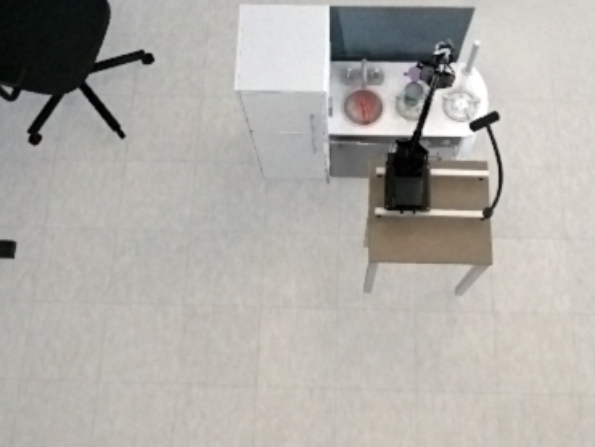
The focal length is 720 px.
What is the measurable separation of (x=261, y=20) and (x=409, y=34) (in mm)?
573

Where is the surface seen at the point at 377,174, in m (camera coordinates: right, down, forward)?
(0.266, -0.163, 2.367)

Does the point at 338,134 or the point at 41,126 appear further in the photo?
the point at 41,126

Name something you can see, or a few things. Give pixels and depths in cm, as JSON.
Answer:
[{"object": "freezer door", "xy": [287, 118], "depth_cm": 240.1}, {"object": "fridge door", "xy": [274, 159], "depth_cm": 278.8}, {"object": "sink bowl", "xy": [351, 108], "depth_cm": 263.0}]

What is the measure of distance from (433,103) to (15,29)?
1623mm

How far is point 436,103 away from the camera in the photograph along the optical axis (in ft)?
8.426

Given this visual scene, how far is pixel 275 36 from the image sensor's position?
2.258 m

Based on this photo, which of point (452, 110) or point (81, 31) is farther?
point (81, 31)

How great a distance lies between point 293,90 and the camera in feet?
7.226

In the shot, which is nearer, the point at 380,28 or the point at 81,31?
the point at 380,28

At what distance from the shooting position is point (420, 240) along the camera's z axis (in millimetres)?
2332

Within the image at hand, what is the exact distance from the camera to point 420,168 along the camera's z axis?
225.1 centimetres

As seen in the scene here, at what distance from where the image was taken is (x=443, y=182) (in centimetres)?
238.2

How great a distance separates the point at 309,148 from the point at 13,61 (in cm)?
117.2

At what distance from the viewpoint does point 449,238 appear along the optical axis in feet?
7.639

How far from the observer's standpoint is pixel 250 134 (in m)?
2.548

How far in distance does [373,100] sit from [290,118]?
0.389 metres

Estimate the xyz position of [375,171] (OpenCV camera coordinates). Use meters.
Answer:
(0.265, -0.177, 2.406)
